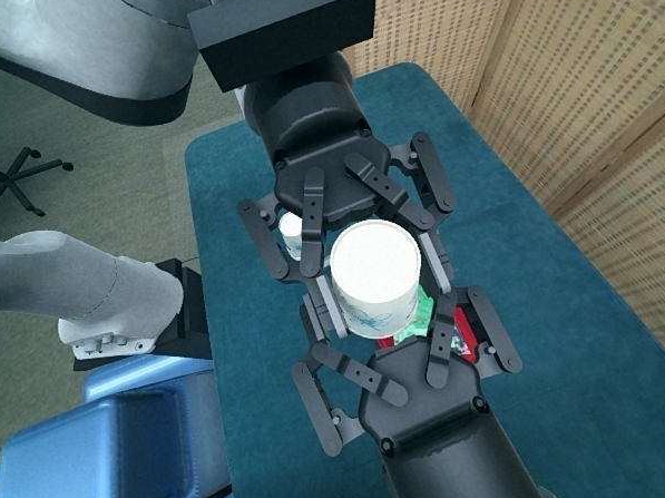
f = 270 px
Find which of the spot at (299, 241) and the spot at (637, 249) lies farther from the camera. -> I'd go with the spot at (637, 249).
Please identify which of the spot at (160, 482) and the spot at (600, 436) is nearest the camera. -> The nearer one is the spot at (600, 436).
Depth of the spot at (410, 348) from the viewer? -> Estimated at 18.7 cm.
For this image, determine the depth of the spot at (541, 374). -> Maybe 42.8 cm.
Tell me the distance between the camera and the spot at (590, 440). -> 38.7 cm or so.
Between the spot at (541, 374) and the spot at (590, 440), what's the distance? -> roughly 9.4 cm
